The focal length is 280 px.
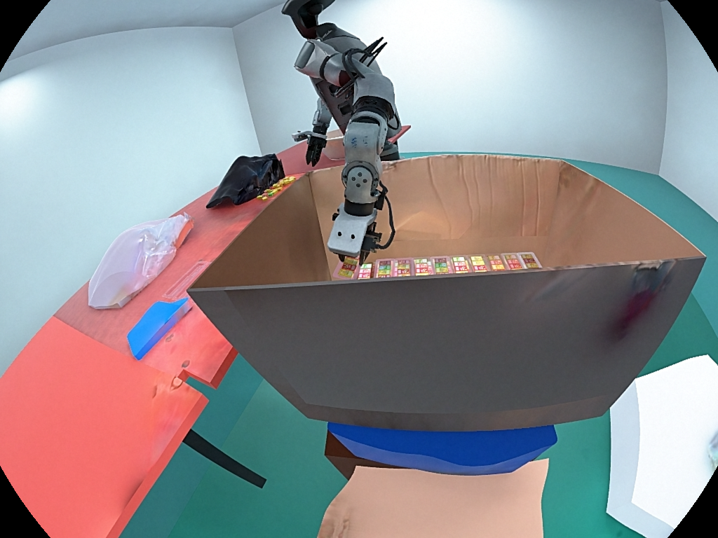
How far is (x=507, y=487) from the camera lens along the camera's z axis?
402 millimetres

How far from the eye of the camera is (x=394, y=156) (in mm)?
684

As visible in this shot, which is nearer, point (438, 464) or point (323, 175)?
point (438, 464)

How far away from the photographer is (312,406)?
1.218ft

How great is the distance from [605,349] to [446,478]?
0.438m

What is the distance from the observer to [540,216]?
508mm

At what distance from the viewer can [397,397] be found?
0.305m

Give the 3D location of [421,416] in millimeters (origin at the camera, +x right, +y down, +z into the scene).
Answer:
(84, 197, 335)

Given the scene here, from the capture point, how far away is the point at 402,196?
543mm

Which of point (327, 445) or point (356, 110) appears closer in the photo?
point (356, 110)

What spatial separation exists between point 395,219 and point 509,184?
24.8 cm

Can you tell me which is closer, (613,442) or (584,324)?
(584,324)

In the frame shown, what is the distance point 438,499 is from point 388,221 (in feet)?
1.954

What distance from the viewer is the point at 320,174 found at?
0.527m

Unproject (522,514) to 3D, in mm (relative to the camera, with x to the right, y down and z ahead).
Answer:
(327, 491, 342)

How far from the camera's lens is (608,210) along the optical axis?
0.316 metres

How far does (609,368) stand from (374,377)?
0.965ft
